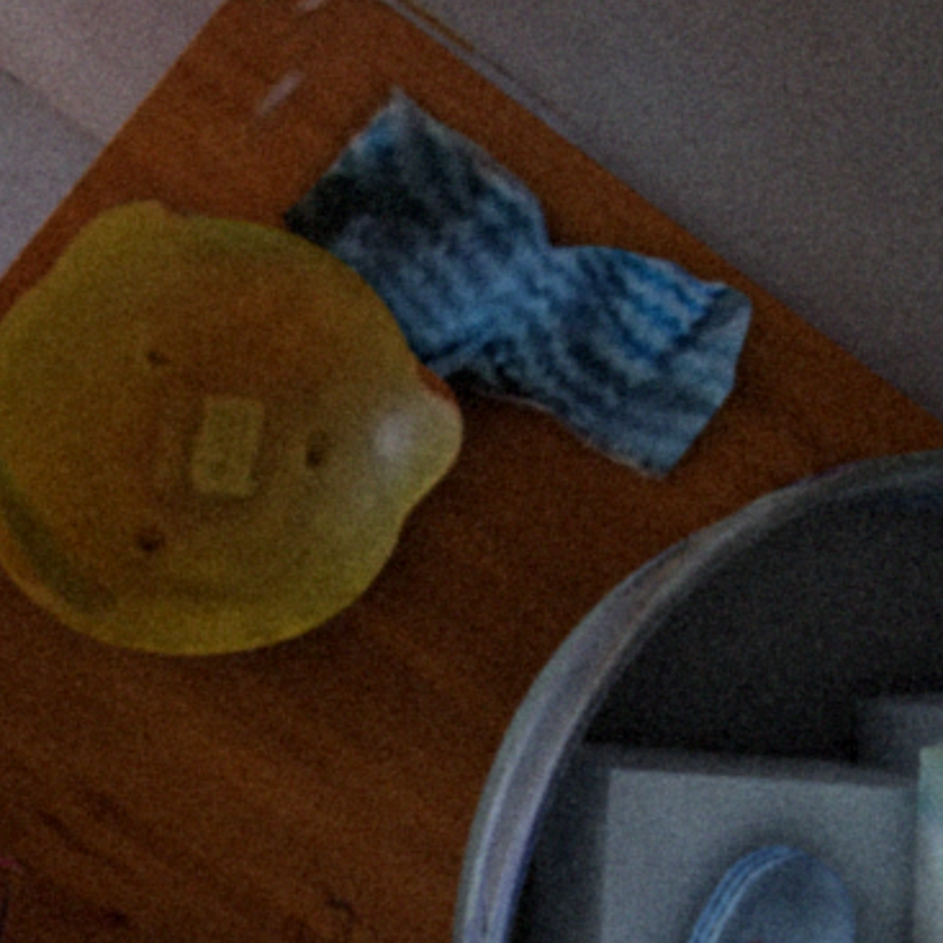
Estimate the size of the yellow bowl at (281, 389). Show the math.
Physical size: about 19.2 cm
Edges: (67, 624), (326, 249)
Size in the image = sqrt((326 - 67)^2 + (624 - 249)^2) = 456 px
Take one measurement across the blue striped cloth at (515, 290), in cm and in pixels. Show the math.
Physical size: about 22.1 cm
Edges: (324, 176), (715, 411)
Size in the image = sqrt((715 - 324)^2 + (411 - 176)^2) = 456 px
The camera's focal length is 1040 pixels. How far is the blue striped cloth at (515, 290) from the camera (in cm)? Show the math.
Distance = focal length * physical size / size in the image = 1040 * 22.1 / 456 = 50.4 cm
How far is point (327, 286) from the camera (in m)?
0.46
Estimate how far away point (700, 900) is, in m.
0.30
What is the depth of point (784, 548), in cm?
39.3
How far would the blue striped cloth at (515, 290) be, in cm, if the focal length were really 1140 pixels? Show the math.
Distance = focal length * physical size / size in the image = 1140 * 22.1 / 456 = 55.2 cm
